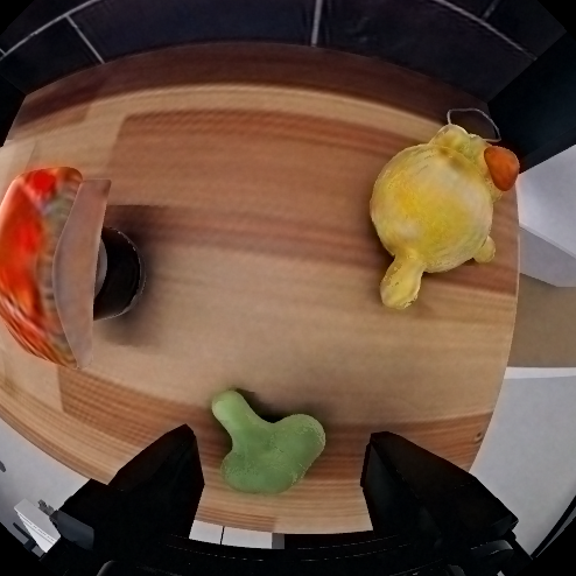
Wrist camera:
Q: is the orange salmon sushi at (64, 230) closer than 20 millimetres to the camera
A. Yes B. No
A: B. No
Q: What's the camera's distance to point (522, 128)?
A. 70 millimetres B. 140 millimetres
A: A. 70 millimetres
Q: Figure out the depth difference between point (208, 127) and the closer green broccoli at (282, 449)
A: 20 millimetres
